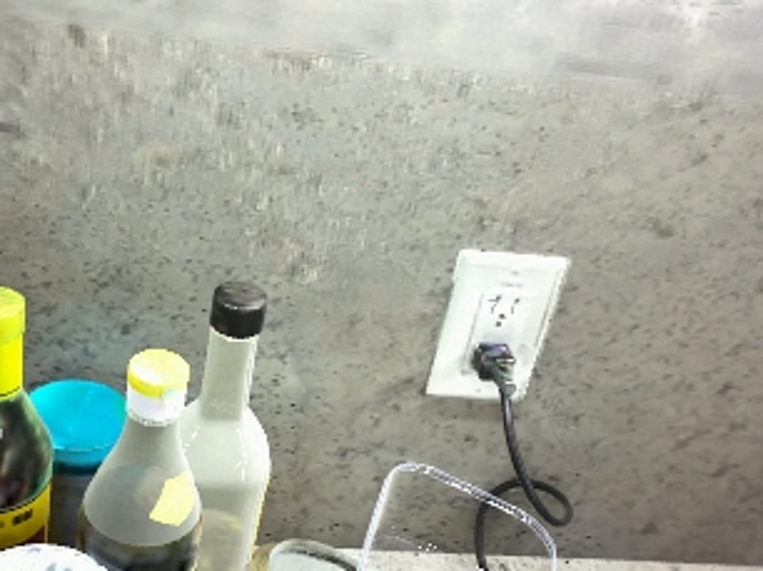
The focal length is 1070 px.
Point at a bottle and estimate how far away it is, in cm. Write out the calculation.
Pixel: (155, 549)
Endpoints: (95, 477), (194, 485)
Span in pixels = sqrt((194 - 95)^2 + (485 - 477)^2) = 99 px
Real span ≈ 5.3 cm
Distance from the camera = focal length * real span / span in pixels = 1070 * 5.3 / 99 = 57.3 cm
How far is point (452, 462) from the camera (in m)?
0.77
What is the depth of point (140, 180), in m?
0.64
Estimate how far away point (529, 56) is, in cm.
61.6
